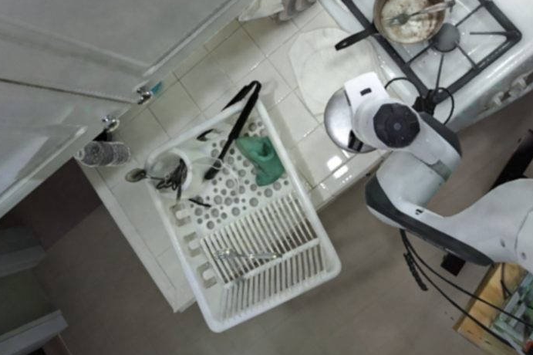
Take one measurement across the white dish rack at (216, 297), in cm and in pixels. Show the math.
Physical size ≈ 34.3 cm
Edge pixels: (173, 248), (302, 185)
Apparent size = √((302 - 173)² + (248 - 185)²) = 144 px
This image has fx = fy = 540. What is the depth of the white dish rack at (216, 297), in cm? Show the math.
Distance = focal length · physical size / apparent size = 540 · 34.3 / 144 = 128.6 cm
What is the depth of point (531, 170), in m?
2.062
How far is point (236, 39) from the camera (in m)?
1.396
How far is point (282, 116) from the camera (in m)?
1.350
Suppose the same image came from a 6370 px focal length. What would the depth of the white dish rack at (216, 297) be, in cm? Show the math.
Distance = focal length · physical size / apparent size = 6370 · 34.3 / 144 = 1517.3 cm
